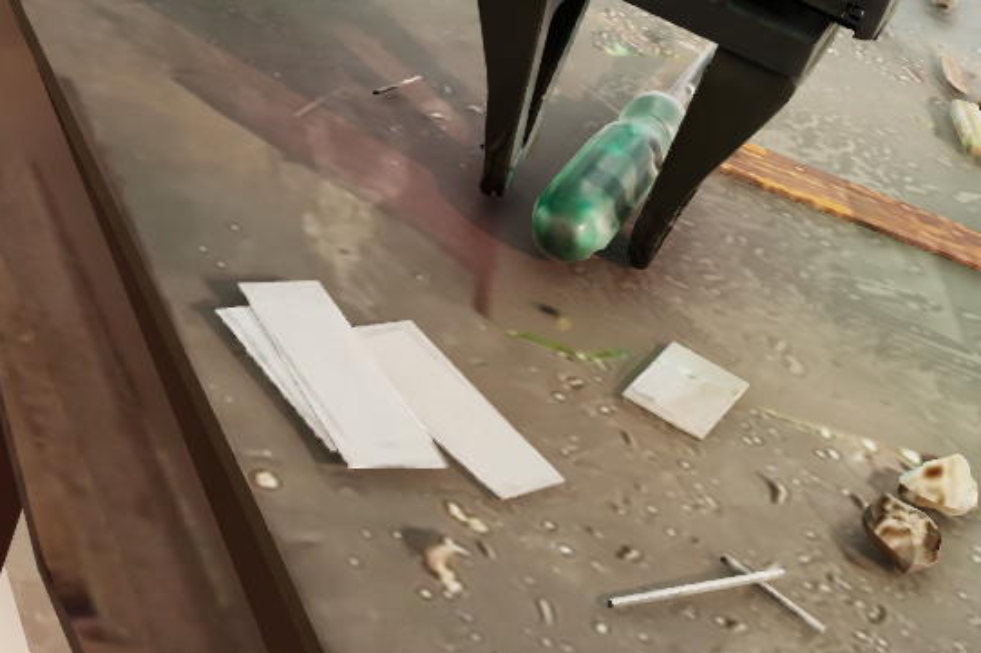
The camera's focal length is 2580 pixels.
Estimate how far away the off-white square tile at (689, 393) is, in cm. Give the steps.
Physical size ≈ 2.0 cm
Edges: (646, 368), (725, 413)
Size in the image = √((725 - 646)² + (413 - 368)²) = 91 px
Depth = focal length · physical size / size in the image = 2580 · 2.0 / 91 = 56.7 cm
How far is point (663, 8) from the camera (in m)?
0.572
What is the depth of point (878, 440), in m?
0.596
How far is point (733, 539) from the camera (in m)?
0.541
